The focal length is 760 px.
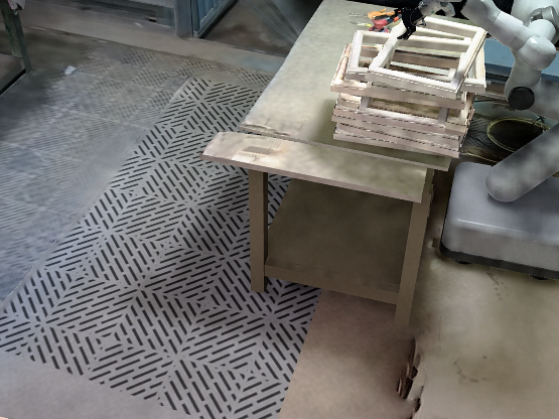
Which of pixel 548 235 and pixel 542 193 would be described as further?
pixel 542 193

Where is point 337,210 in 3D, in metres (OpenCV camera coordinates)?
(0.271, 0.002, 3.494)

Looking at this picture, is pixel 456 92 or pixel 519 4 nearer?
pixel 456 92

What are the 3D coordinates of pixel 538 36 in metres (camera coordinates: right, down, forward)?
(0.825, -0.550, 2.383)

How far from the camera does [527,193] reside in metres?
3.439

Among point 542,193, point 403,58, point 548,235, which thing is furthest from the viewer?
point 542,193

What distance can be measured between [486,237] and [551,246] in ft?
0.894

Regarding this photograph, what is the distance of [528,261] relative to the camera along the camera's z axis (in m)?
3.315

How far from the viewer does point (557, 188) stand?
346.8 centimetres

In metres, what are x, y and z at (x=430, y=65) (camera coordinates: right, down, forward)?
(0.593, -0.563, 2.949)

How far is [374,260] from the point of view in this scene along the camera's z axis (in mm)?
3243

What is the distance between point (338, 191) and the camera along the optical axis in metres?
3.595

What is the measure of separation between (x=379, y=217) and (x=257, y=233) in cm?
65.5

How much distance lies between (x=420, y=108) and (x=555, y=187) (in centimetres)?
88.0

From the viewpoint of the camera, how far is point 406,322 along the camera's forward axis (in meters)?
3.187

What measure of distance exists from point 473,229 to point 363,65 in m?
0.898

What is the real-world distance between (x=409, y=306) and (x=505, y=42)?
1.197 meters

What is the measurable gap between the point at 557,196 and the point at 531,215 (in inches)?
7.87

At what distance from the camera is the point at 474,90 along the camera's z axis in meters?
2.582

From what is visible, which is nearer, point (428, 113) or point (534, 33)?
point (534, 33)

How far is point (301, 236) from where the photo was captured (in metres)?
3.356

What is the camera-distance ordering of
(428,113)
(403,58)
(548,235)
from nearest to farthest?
(428,113) → (403,58) → (548,235)

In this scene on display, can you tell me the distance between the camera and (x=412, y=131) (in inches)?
109.33
